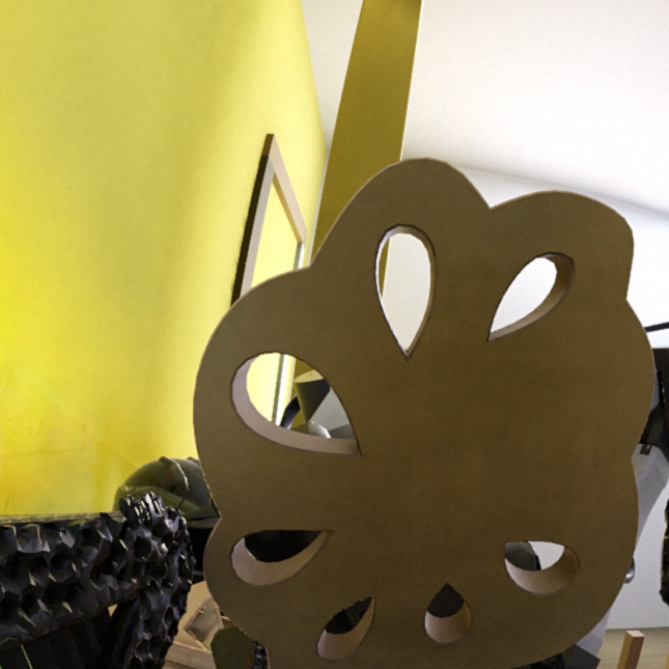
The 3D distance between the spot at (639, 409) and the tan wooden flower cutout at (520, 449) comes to 2 centimeters.
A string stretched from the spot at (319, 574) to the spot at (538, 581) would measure 4 centimeters.
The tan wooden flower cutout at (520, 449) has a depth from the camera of 7 centimeters.
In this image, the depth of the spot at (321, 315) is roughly 8 centimeters.
